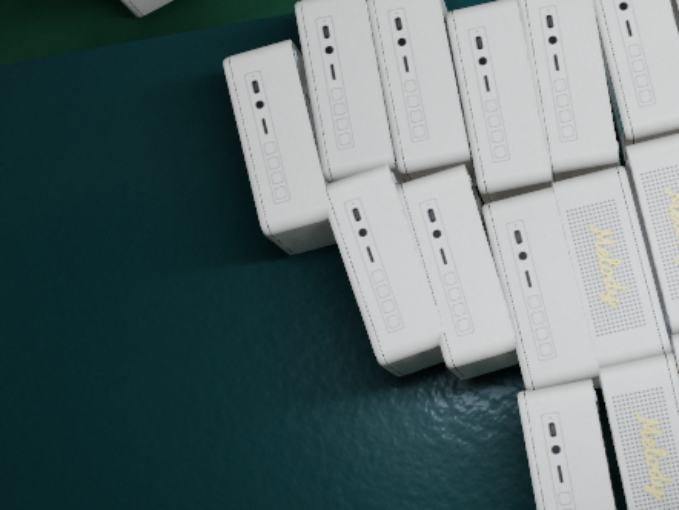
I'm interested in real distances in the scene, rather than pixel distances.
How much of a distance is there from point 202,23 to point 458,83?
0.920 ft

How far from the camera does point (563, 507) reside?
1081 millimetres

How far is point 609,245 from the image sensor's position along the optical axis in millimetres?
1106

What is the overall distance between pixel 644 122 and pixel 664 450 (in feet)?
0.76

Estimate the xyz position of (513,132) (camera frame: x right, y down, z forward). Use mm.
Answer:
(125, -87, 1132)

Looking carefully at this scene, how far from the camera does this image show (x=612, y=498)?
1.08 meters

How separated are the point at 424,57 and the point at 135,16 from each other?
0.29 m

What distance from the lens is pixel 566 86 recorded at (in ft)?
3.71

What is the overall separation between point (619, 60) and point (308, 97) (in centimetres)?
23.3

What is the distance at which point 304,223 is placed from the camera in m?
1.16

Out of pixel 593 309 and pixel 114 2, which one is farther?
pixel 114 2

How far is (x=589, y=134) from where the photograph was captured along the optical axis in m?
1.12

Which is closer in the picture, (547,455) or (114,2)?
(547,455)

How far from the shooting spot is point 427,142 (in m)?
1.14

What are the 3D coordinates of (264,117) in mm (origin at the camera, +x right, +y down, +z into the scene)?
(-54, -101, 1168)

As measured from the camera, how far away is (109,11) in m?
1.35

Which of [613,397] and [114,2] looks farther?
[114,2]

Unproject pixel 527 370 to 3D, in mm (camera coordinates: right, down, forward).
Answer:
(131, 81, 1102)

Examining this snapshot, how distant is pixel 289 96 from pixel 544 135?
190 mm

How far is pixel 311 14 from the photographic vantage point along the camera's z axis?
117.5 cm

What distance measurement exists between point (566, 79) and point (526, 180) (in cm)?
7.8
